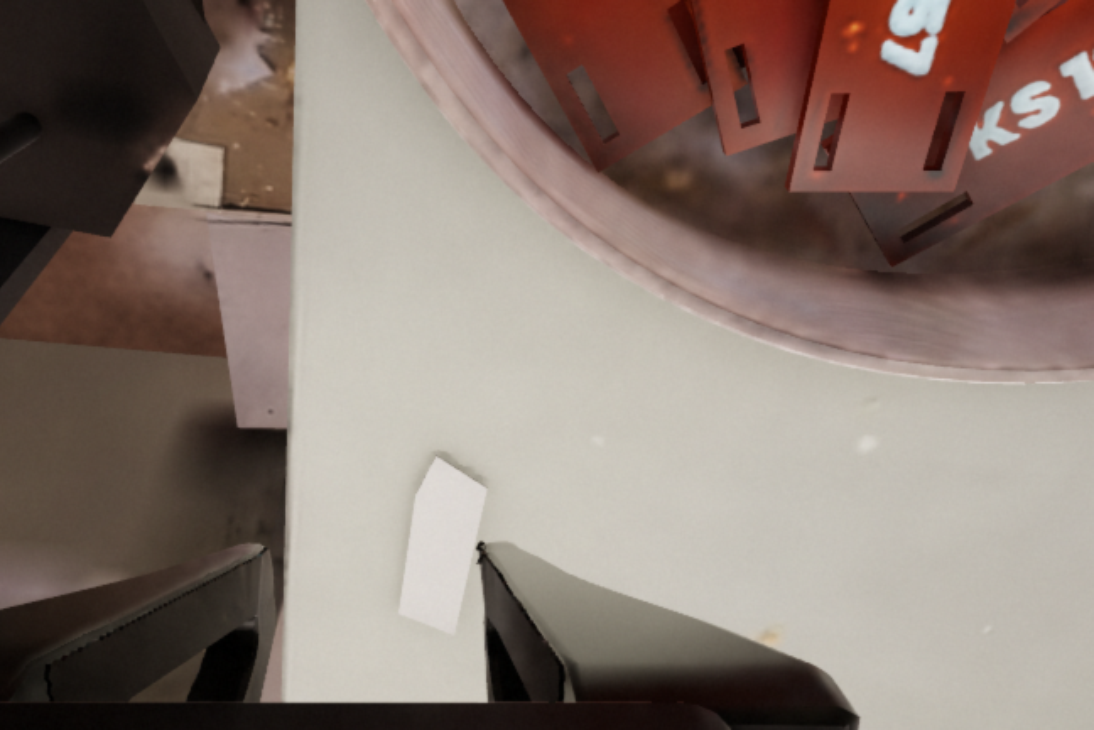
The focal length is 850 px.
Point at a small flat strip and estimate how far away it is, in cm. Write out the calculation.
Position in the image: (456, 495)
Opposite edges: (410, 537), (472, 551)
Span in pixels = √((472 - 410)² + (551 - 537)²) = 64 px
Real span ≈ 1.6 cm
Distance from the camera = focal length × real span / span in pixels = 850 × 1.6 / 64 = 21.2 cm
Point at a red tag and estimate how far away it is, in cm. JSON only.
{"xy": [767, 58], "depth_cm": 13.4}
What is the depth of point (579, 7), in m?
0.134
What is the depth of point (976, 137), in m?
0.142
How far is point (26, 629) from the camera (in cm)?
7.2
